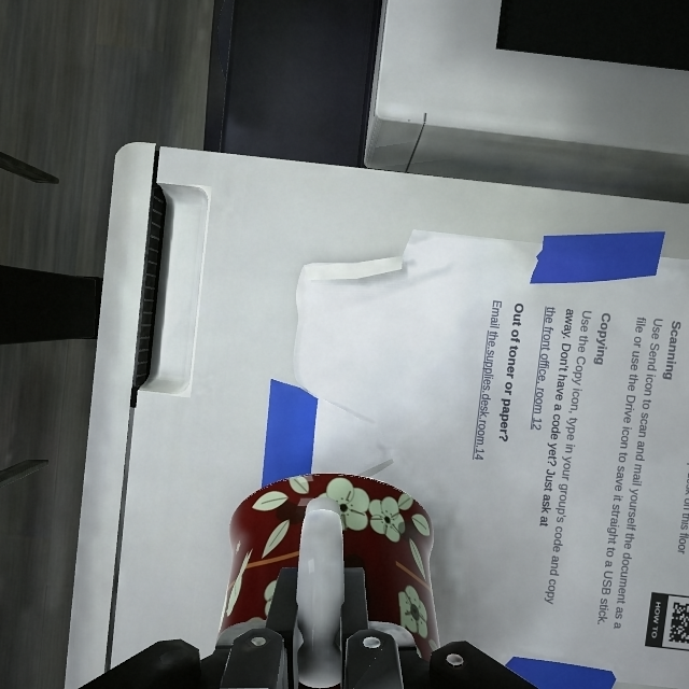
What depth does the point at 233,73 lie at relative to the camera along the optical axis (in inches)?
17.62

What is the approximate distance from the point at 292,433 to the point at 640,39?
0.809 feet

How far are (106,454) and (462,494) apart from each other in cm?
18.2

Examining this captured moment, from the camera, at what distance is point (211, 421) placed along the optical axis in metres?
0.285

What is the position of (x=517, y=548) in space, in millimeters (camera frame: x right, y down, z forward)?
(87, 103, 287)

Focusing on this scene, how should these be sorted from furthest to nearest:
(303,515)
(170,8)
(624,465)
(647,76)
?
(170,8) → (624,465) → (647,76) → (303,515)

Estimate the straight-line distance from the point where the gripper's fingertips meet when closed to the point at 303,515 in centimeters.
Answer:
4.7

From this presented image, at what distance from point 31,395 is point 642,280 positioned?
132.0 centimetres

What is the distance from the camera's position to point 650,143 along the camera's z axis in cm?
26.4

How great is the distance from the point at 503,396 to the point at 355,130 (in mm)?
243

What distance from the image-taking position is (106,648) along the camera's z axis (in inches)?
11.41

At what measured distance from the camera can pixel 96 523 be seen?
0.291 metres

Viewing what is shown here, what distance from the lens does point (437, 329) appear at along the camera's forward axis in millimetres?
282

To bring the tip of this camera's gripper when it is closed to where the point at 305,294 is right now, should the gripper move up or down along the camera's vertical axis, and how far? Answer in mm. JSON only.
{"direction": "up", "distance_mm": 103}

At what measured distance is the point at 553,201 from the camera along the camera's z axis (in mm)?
280

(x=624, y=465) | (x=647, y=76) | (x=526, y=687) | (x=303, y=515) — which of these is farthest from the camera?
(x=624, y=465)

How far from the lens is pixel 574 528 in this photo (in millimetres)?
286

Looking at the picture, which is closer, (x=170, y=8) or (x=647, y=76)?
(x=647, y=76)

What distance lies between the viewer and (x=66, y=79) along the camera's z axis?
1253mm

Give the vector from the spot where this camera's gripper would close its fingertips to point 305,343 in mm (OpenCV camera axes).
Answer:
(-13, -79, 106)

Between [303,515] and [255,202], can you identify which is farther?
[255,202]

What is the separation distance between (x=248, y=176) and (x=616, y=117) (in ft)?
0.577

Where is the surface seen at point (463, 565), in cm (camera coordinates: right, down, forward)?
(6.0, 11.2, 28.7)

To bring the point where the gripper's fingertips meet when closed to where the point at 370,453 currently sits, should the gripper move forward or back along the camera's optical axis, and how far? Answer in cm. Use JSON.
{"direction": "forward", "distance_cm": 11.0}

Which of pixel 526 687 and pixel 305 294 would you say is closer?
pixel 526 687

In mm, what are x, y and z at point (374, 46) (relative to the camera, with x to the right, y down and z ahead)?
(22, -218, 416)

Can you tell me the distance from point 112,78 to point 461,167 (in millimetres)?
1198
